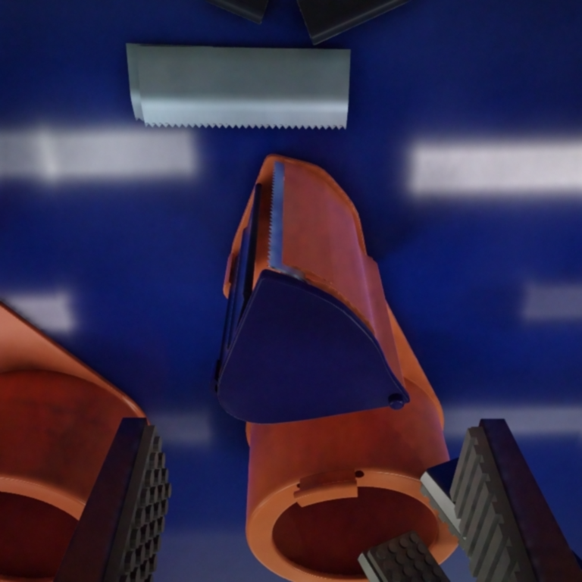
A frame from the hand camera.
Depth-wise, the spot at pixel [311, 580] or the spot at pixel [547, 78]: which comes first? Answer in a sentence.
Between the spot at pixel [547, 78] and the spot at pixel [311, 580], the nearer to the camera turns out to be the spot at pixel [547, 78].

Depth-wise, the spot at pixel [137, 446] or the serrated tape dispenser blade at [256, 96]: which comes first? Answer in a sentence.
Between the serrated tape dispenser blade at [256, 96] and the spot at pixel [137, 446], the nearer to the camera turns out to be the spot at pixel [137, 446].

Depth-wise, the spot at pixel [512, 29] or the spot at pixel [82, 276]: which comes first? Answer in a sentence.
Between the spot at pixel [82, 276] and the spot at pixel [512, 29], the nearer to the camera turns out to be the spot at pixel [512, 29].

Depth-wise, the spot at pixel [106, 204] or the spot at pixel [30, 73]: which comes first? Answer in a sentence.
Between the spot at pixel [30, 73] and the spot at pixel [106, 204], the nearer to the camera turns out to be the spot at pixel [30, 73].

